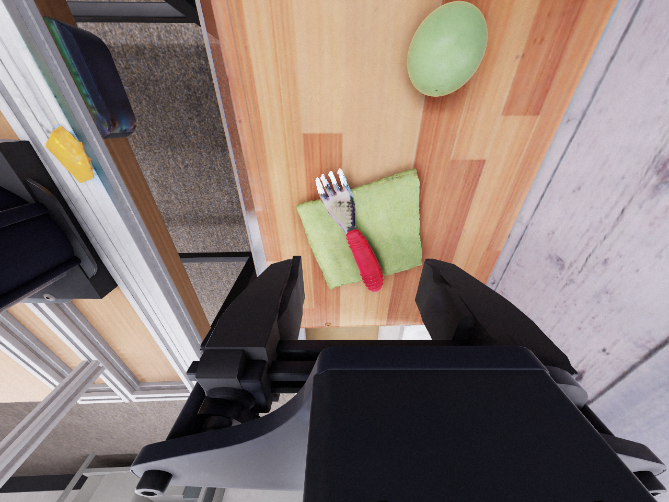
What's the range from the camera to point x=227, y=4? Maybe 129 millimetres.
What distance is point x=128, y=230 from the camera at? Its depth is about 192 millimetres.
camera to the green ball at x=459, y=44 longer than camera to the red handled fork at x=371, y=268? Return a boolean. false
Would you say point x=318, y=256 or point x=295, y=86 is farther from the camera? Farther: point x=318, y=256
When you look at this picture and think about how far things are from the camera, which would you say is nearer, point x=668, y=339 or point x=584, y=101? Point x=668, y=339 sits closer.
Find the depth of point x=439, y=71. It's 120 millimetres away.
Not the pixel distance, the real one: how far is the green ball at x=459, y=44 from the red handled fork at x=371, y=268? It's about 160 millimetres.
